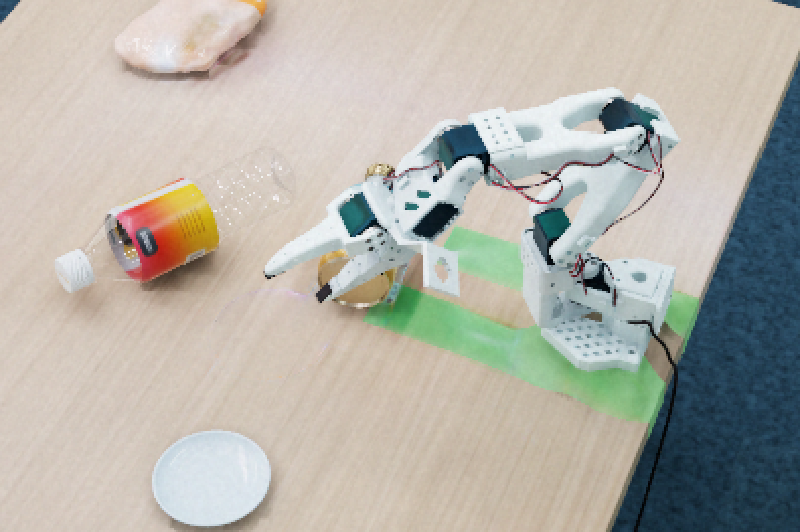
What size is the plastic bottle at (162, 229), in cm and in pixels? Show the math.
True span ≈ 18.7 cm
Edge pixels: (89, 263), (293, 170)
Span in the image = √((293 − 89)² + (263 − 170)²) = 224 px
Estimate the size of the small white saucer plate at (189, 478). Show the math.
True span ≈ 9.0 cm
Edge pixels: (152, 478), (270, 478)
Span in the image = 270 − 152 = 118 px
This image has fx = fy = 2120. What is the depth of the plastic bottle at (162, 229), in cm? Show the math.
Distance = focal length × true span ÷ span in the image = 2120 × 18.7 ÷ 224 = 177.0 cm
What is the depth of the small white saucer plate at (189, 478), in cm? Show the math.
Distance = focal length × true span ÷ span in the image = 2120 × 9.0 ÷ 118 = 161.7 cm
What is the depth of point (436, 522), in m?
1.638
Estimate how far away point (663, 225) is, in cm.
189.6
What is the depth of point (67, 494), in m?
1.628
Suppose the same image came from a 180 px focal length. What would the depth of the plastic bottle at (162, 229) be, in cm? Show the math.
Distance = focal length × true span ÷ span in the image = 180 × 18.7 ÷ 224 = 15.0 cm
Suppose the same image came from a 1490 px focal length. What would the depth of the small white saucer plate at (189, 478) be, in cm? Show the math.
Distance = focal length × true span ÷ span in the image = 1490 × 9.0 ÷ 118 = 113.6 cm
